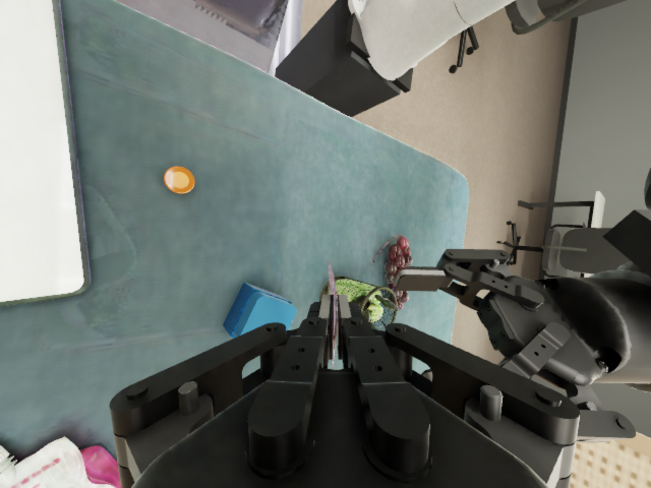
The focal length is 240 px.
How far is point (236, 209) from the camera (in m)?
0.314
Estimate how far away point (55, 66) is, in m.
0.206
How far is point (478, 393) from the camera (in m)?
0.072
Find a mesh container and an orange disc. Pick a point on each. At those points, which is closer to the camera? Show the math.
Mesh container: at (361, 304), depth ≈ 33.6 cm
Orange disc: at (178, 177), depth ≈ 26.5 cm
Comparison: 26.5 < 33.6
Closer: orange disc
